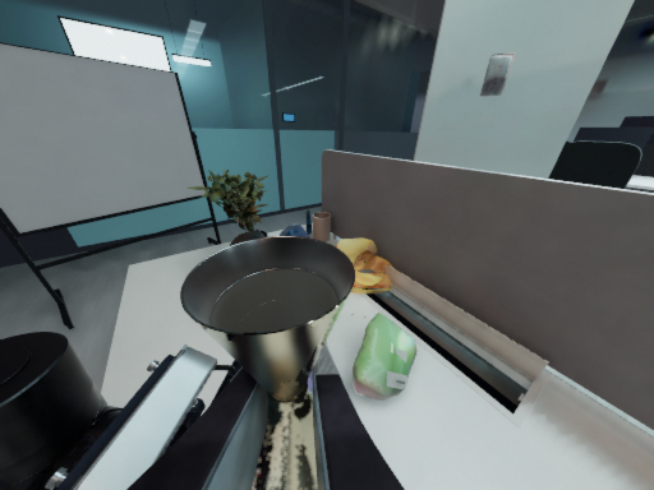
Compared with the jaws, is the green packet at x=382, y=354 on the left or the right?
right
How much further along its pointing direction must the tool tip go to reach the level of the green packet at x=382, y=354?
0.208 meters
